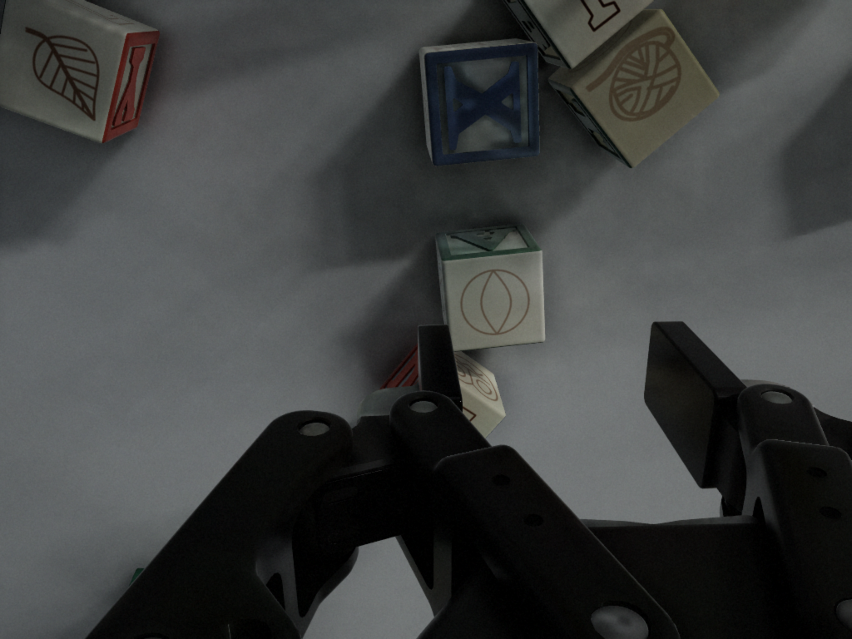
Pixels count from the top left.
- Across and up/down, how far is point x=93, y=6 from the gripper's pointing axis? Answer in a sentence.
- In gripper coordinates, pointing the fingers straight at point x=93, y=6 calls for a shift of 12.0 centimeters to the left and 8.0 centimeters up.
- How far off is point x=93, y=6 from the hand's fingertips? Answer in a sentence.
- That's about 16.0 centimeters.
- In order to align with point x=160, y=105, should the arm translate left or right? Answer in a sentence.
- It's left for point x=160, y=105.
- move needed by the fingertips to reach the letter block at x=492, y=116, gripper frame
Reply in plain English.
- 0.9 centimeters to the left, 5.2 centimeters up and 4.6 centimeters forward, gripper frame.
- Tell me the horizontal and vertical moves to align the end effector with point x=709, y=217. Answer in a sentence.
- Translate 7.0 centimeters to the right and 1.5 centimeters up.
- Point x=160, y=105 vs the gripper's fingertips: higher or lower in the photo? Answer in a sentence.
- In the photo, point x=160, y=105 appears higher than the gripper's fingertips.
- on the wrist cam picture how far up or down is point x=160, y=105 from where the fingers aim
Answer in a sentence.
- Shift 5.3 centimeters up to line up.
